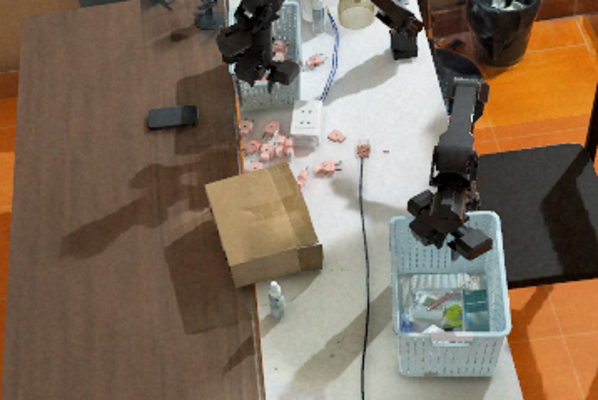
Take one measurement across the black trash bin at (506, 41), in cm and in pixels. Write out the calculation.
True size ≈ 22.8 cm
Edge pixels: (466, 3), (532, 26)
Apparent size = √((532 - 466)² + (26 - 3)²) = 70 px
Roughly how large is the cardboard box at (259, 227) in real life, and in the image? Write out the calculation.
True size ≈ 20.5 cm
Edge pixels: (220, 239), (308, 213)
Apparent size = √((308 - 220)² + (239 - 213)²) = 92 px
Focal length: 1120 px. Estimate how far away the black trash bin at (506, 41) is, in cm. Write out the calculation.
Distance from the camera = focal length × true size / apparent size = 1120 × 22.8 / 70 = 364.8 cm
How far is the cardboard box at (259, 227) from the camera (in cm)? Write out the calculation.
Distance from the camera = focal length × true size / apparent size = 1120 × 20.5 / 92 = 249.6 cm
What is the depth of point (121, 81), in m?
3.031
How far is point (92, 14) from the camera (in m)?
3.235
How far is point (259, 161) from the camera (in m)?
2.725
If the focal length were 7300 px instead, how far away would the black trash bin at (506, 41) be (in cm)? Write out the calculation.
Distance from the camera = focal length × true size / apparent size = 7300 × 22.8 / 70 = 2377.7 cm
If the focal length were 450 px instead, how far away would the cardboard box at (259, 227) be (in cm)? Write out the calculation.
Distance from the camera = focal length × true size / apparent size = 450 × 20.5 / 92 = 100.3 cm
